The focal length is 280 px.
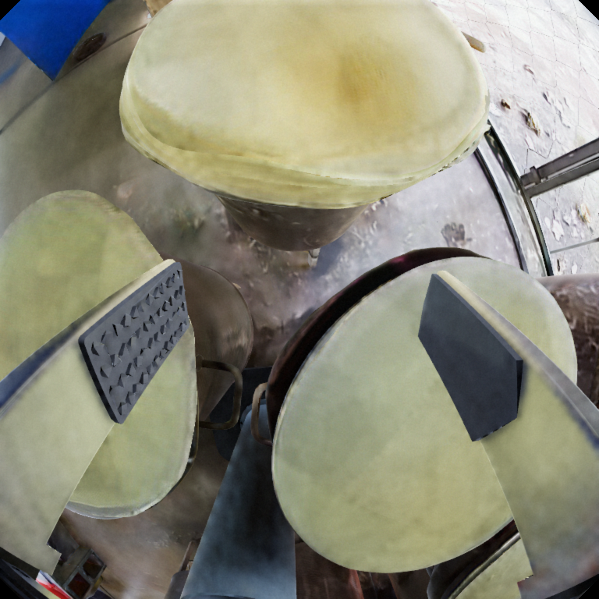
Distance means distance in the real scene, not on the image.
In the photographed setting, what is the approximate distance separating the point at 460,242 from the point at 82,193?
1.24 m

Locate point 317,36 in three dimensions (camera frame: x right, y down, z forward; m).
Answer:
(0.017, -0.250, 0.185)

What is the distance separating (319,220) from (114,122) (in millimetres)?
1358

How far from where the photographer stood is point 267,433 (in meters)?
0.74

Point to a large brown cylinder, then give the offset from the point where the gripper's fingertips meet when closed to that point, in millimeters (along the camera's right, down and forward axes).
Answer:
[291, 388], offset (-9, 76, 141)

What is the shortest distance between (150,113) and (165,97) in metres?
0.02

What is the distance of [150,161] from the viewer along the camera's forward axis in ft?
3.30

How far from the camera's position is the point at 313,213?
369mm

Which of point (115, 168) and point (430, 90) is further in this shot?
point (115, 168)

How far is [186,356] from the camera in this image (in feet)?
0.76

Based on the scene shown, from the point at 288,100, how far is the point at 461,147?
0.513 ft

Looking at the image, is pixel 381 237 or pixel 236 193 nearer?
pixel 236 193

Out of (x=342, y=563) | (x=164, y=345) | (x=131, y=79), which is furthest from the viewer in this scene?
(x=342, y=563)

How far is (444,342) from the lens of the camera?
74 millimetres

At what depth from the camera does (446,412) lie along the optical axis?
21.9 centimetres

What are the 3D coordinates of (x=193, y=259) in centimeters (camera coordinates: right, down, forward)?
(-40.1, -15.2, 101.2)

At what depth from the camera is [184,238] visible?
101.0 centimetres

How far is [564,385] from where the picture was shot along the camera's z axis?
1.25 inches
